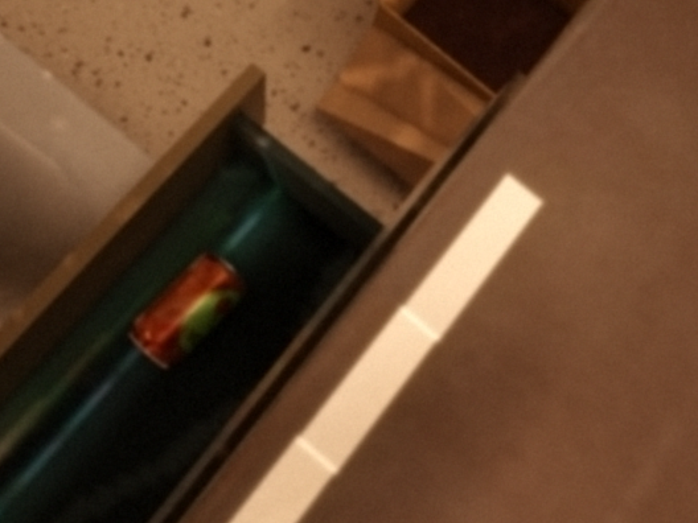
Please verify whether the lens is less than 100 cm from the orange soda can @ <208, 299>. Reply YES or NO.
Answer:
YES
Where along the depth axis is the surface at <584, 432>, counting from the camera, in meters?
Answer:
Somewhere near 0.163 m.
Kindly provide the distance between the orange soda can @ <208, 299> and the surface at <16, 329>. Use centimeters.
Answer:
Close to 17.5 cm.
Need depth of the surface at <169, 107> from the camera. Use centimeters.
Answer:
It's 103.7 cm away.
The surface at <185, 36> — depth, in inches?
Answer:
I'd say 41.8 in.
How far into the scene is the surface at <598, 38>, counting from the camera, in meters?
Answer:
It's roughly 0.183 m from the lens.
